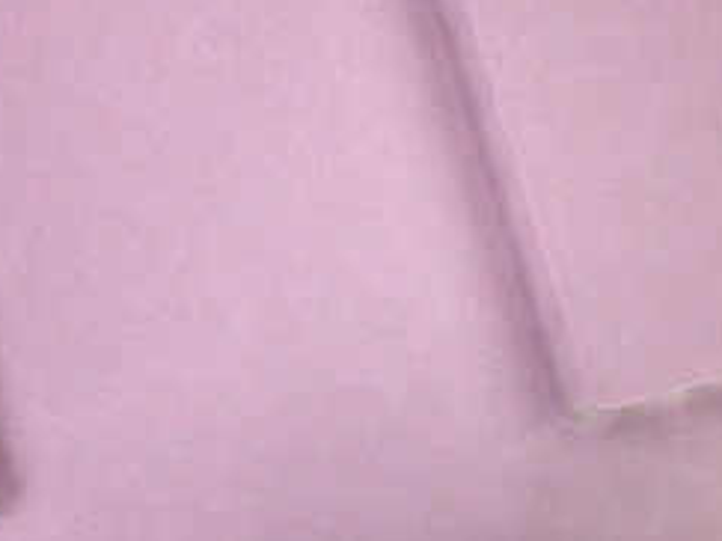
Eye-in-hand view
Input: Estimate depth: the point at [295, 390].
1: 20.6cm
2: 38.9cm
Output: 1: 20.6cm
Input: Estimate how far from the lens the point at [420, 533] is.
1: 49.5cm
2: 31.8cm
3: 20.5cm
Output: 3: 20.5cm
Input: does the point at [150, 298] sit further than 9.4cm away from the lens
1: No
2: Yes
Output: 2: Yes
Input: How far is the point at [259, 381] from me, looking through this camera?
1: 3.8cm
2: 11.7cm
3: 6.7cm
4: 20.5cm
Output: 4: 20.5cm
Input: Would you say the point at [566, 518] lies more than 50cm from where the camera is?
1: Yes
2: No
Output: 2: No
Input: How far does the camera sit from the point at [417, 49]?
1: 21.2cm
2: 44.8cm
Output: 1: 21.2cm
